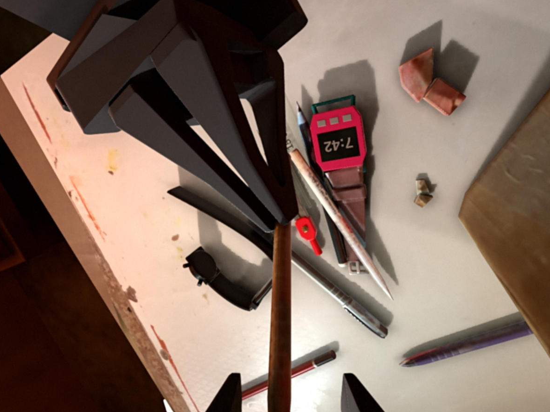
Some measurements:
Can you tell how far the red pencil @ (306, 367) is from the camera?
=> 30.3 cm
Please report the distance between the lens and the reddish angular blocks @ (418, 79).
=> 19.9 cm
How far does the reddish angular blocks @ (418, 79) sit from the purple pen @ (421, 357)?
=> 22.3 cm
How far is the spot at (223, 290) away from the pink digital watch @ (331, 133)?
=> 17.5 cm
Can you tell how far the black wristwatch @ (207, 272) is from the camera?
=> 28.9 cm
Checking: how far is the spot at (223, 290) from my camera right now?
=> 29.2 cm
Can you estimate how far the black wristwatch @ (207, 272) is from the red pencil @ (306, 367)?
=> 13.7 cm
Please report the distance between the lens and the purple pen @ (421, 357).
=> 26.2 cm
